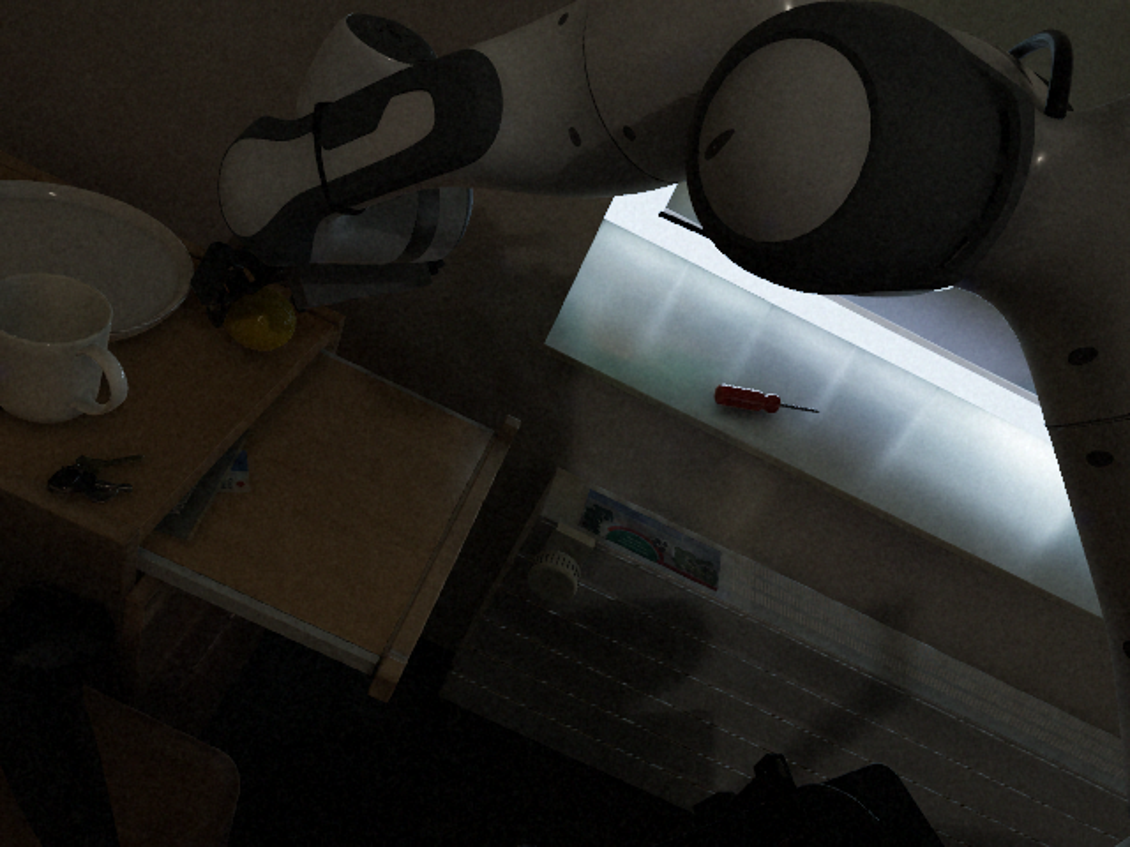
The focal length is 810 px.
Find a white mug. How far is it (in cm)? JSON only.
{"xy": [64, 359], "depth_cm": 64.0}
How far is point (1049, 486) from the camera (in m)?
1.303
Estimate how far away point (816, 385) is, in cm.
124.0
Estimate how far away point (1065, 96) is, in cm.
27.5
